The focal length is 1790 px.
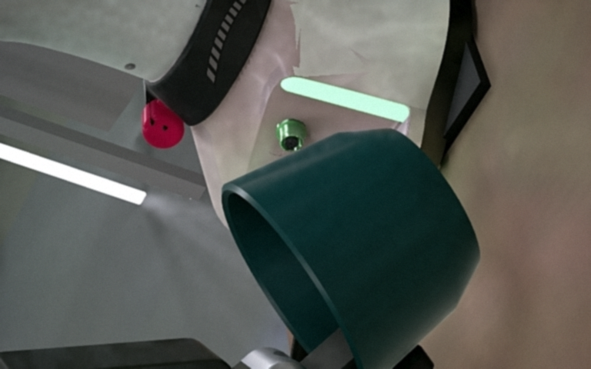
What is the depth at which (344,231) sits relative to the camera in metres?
0.43

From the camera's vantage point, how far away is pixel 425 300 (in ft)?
1.46

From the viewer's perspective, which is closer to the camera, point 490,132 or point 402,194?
point 402,194

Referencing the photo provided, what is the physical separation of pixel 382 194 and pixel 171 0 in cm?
56.3

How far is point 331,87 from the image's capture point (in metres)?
1.01

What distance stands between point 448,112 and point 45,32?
233 mm

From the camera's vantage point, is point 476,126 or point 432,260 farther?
point 476,126

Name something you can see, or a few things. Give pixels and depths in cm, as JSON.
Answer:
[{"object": "teal cup", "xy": [351, 233], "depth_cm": 43.4}]

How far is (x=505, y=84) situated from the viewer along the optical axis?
98.8cm

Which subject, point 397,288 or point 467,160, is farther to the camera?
point 467,160

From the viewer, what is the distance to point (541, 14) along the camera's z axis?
38.43 inches

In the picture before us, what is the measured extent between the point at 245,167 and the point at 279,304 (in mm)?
562

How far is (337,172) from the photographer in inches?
17.47

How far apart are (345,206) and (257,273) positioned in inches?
2.32

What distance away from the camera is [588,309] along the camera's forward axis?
0.84 m

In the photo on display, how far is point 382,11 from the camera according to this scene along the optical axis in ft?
3.36

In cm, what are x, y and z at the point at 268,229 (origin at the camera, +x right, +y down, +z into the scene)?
(-0.7, 1.2, 48.5)

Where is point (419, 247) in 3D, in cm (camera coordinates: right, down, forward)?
(3.0, 1.6, 44.0)
